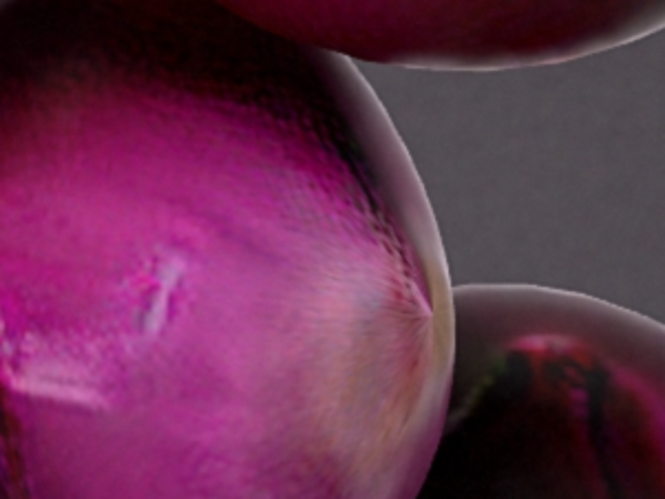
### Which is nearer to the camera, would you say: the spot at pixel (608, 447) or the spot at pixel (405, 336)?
The spot at pixel (405, 336).

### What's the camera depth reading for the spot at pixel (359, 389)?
17.2 cm.

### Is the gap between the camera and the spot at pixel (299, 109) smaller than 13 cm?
No.

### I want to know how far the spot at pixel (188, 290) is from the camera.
17.0 cm.

